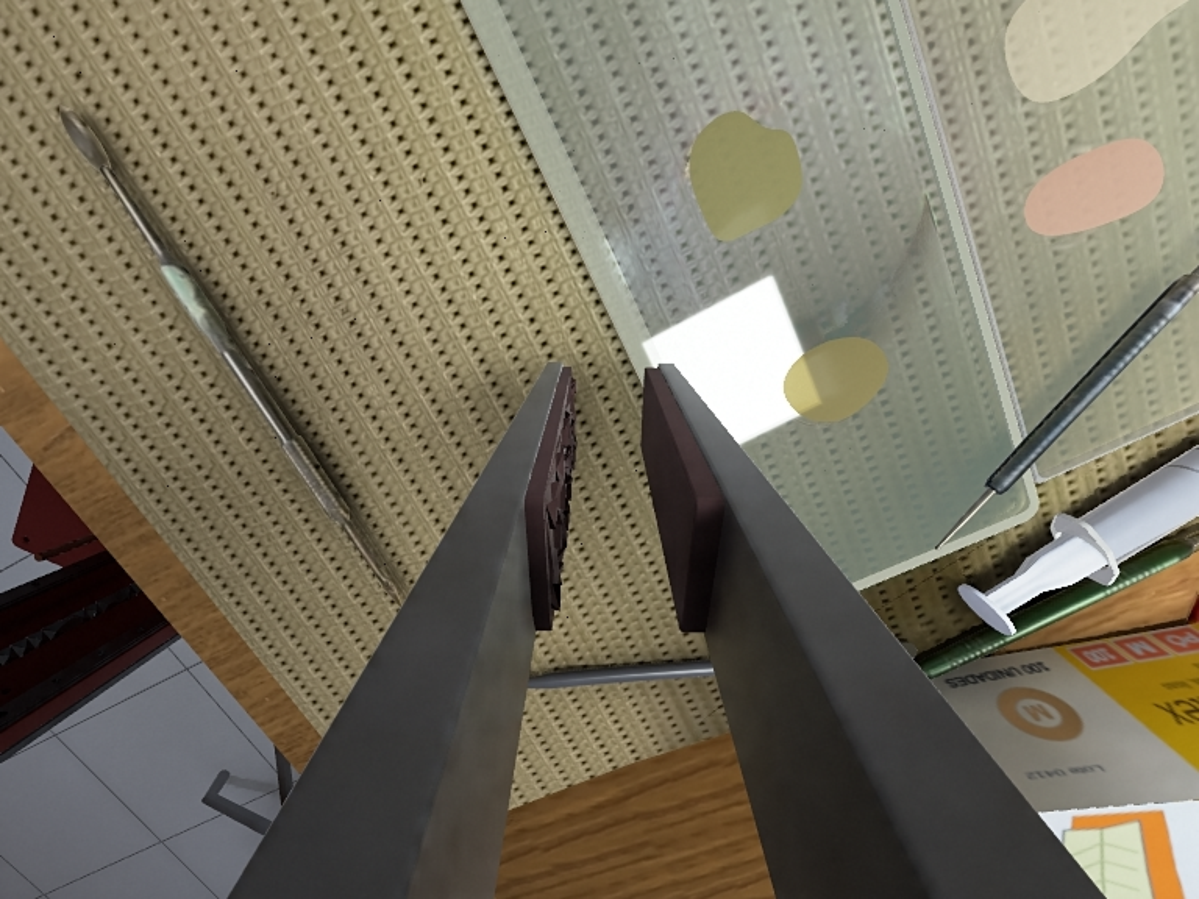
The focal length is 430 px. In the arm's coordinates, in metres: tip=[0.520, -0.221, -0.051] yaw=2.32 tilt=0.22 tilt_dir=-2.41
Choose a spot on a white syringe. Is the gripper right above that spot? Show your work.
White syringe: pixel (1179, 495)
Spot straight below the gripper: (606, 391)
Offset right in the picture: about 0.172 m
Offset up in the picture: about -0.031 m
Picture right, in the arm's axes = (cos(yaw), sin(yaw)) = (cos(2.32), sin(2.32)) = (-0.681, 0.732)
Picture up, in the arm's axes = (-sin(yaw), cos(yaw)) = (-0.732, -0.681)
Move = offset right * picture right + offset up * picture up = 0.172 * (-0.681, 0.732) + (-0.031) * (-0.732, -0.681) = (-0.094, 0.147) m
Goal = tip + move = (0.520, -0.221) + (-0.094, 0.147) = (0.426, -0.074) m
Length of the move = sqrt((-0.094)^2 + 0.147^2) = 0.174 m
Lined up (within 0.02 m)? 0.174 >= 0.02, so no
